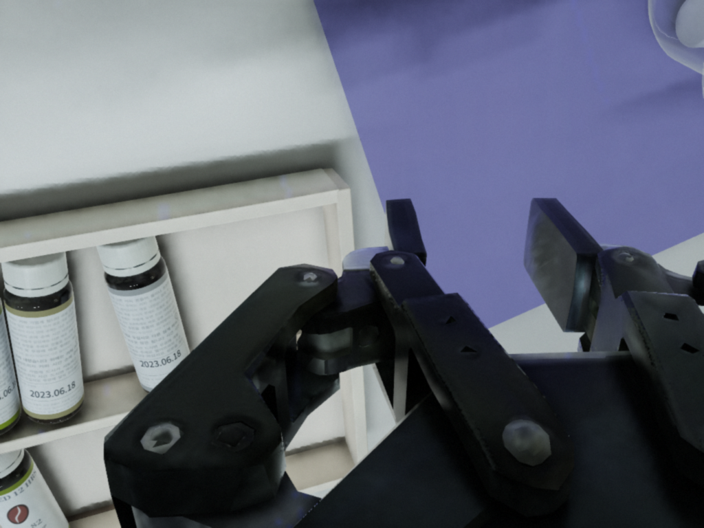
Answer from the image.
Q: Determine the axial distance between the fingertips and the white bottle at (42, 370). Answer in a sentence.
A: The approach-axis offset between the TCP and the white bottle at (42, 370) is 3 centimeters.
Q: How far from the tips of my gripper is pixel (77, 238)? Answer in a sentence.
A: The Euclidean distance from the gripper fingertips to pixel (77, 238) is 13 centimeters.
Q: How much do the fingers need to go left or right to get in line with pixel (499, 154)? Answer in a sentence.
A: The horizontal offset in the image from the tool tip to pixel (499, 154) is 4 centimeters to the right.
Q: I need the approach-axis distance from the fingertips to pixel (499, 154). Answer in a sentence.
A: The forward offset of pixel (499, 154) from the gripper's fingertips along the gripper's pointing direction is 10 centimeters.
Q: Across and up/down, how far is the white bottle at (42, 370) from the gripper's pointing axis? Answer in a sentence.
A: In the gripper's frame, pointing the fingers straight at the white bottle at (42, 370) calls for a shift of 15 centimeters to the left and 7 centimeters down.
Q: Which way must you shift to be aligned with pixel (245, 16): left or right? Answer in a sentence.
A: In this image, pixel (245, 16) sits on the gripper's left.
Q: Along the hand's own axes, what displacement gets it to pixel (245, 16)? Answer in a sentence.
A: The hand-frame displacement from the fingertips to pixel (245, 16) is 7 centimeters to the left, 5 centimeters up and 7 centimeters forward.
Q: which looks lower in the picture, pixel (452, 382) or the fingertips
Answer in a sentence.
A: Pixel (452, 382) is lower in the picture.
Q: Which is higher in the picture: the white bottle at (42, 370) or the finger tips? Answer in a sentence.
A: The finger tips are higher in the picture.
